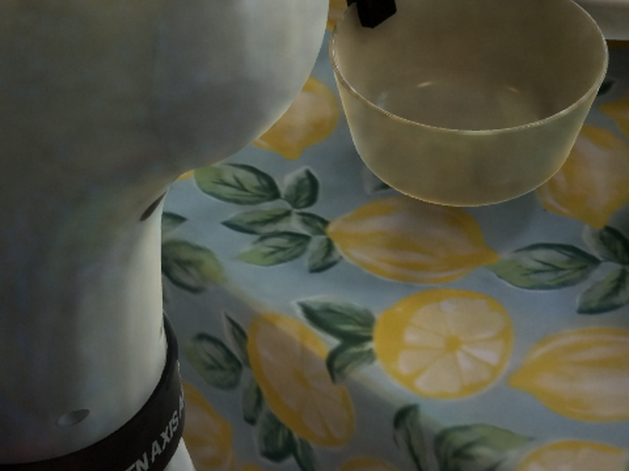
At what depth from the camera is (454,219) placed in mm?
1218

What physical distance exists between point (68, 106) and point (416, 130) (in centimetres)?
46.8

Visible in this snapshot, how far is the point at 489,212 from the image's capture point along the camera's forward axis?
1.22 meters

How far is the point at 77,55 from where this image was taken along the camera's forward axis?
658 millimetres

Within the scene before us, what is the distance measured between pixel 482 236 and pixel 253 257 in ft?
0.41

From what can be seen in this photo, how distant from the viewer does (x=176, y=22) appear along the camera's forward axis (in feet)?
2.13

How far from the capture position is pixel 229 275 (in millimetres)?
1185

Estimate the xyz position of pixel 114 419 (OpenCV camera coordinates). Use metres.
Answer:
(-0.073, 0.067, 0.822)

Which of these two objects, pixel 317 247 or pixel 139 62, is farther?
pixel 317 247

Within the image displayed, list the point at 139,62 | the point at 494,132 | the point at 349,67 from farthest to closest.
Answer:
the point at 349,67, the point at 494,132, the point at 139,62

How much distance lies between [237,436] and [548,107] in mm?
248

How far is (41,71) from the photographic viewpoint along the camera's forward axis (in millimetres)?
667

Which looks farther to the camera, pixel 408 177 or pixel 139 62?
pixel 408 177

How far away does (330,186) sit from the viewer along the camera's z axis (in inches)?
48.87

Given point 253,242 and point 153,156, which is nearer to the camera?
point 153,156

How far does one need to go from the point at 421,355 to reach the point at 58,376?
0.38 metres

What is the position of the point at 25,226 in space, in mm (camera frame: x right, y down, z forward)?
(-93, -3, 727)

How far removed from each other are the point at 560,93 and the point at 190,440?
0.29 meters

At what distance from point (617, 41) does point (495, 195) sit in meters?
0.22

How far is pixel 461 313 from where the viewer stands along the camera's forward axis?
1.16m

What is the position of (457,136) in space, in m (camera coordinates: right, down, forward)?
(0.071, -0.049, 1.119)

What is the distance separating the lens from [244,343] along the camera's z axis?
1.19 meters

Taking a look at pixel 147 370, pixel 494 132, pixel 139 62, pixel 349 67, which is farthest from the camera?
pixel 349 67
